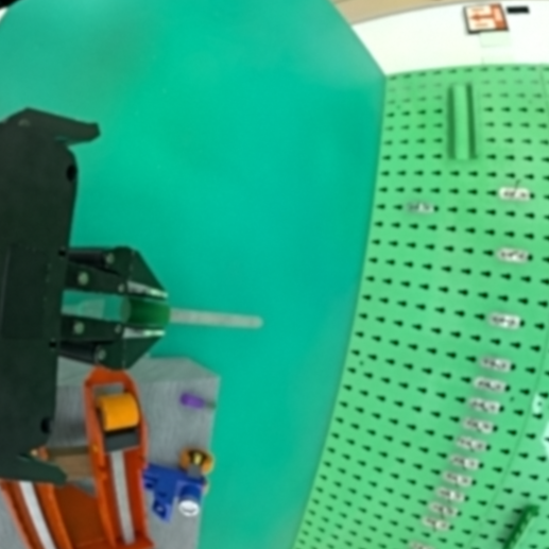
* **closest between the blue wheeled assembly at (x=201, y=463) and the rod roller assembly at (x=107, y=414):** The rod roller assembly.
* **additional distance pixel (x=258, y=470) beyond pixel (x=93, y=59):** 33 centimeters.
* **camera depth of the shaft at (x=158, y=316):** 17 centimeters.
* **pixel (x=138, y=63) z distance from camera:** 31 centimeters.
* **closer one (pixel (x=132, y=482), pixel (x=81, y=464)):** Pixel (x=81, y=464).
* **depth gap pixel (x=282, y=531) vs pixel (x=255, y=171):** 24 centimeters.
